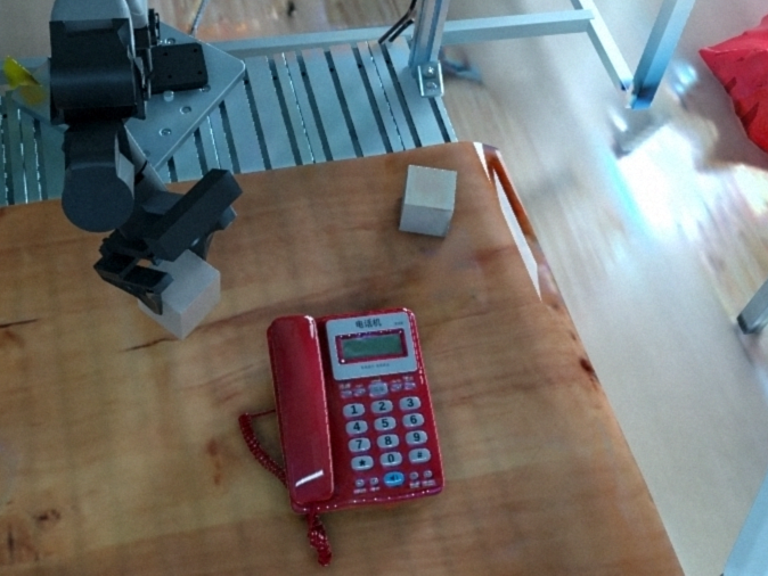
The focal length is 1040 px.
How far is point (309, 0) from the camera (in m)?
2.565
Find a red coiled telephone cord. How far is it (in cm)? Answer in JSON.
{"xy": [245, 419], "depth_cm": 111.9}
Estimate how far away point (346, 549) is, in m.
1.059
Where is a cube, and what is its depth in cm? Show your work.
Location: (416, 212)
Opposite edges: (423, 233), (432, 168)
Span in pixels = √((432 - 423)² + (233 - 168)²) = 66 px
True span ≈ 8.0 cm
Depth = focal length × true span / span in pixels = 1040 × 8.0 / 66 = 126.1 cm
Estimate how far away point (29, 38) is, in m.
2.443
